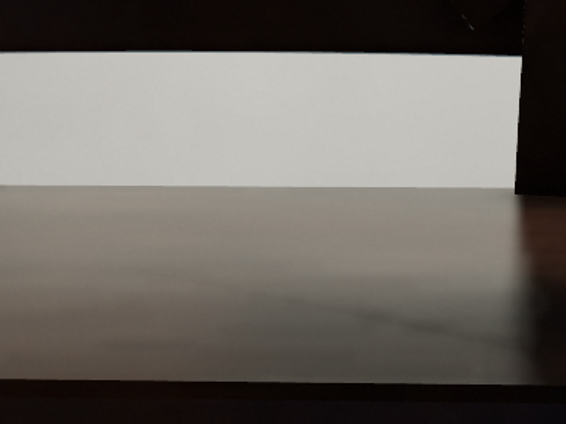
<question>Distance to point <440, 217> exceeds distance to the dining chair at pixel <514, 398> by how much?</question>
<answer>0.340 m.</answer>
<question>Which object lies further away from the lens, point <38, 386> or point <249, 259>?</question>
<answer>Point <249, 259>.</answer>
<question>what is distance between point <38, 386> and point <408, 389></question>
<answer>0.097 m.</answer>
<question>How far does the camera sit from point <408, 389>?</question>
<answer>0.767 m.</answer>
